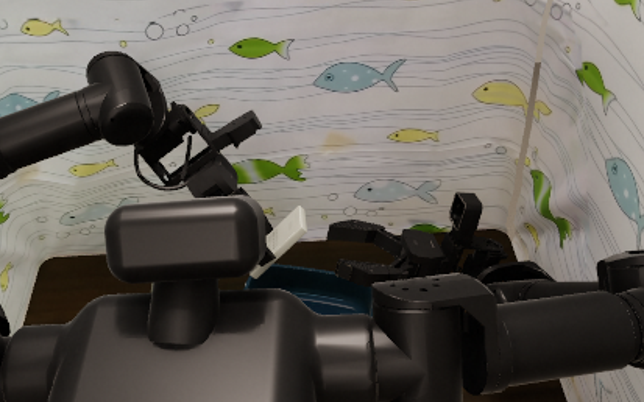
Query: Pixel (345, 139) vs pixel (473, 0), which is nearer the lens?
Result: Pixel (473, 0).
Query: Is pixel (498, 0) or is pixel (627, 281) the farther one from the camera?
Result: Pixel (498, 0).
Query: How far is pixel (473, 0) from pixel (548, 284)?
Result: About 45 cm.
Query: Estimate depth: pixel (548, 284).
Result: About 100 cm.
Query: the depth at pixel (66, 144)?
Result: About 93 cm.
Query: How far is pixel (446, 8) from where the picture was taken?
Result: About 110 cm.
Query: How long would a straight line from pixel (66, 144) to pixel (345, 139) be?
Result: About 53 cm.
